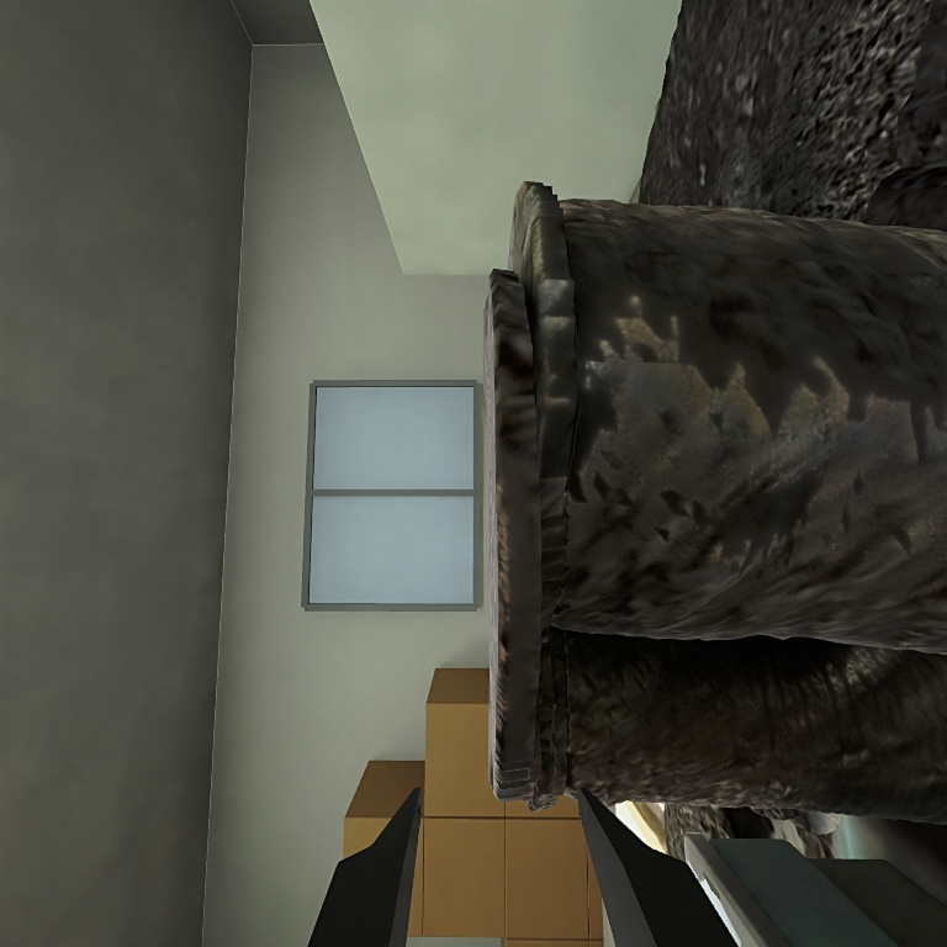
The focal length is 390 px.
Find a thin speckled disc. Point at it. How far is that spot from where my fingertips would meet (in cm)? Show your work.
Where the fingertips would meet: at (501, 801), depth ~ 10.6 cm
Thin speckled disc: at (506, 576), depth ~ 8.7 cm
Ahead = object depth - fingertip depth = 8.7 - 10.6 = -1.9 cm
Right of the fingertips ~ 0.0 cm
Down from the fingertips ~ -6.6 cm
Straight-line distance = sqrt(ahead**2 + right**2 + down**2) = sqrt((-1.9)**2 + 0.0**2 + (-6.6)**2) = 6.9 cm
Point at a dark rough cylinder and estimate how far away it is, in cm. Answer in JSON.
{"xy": [863, 744], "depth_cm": 29.2}
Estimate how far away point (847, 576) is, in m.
0.137
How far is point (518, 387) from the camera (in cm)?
9.7
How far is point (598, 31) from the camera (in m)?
0.647
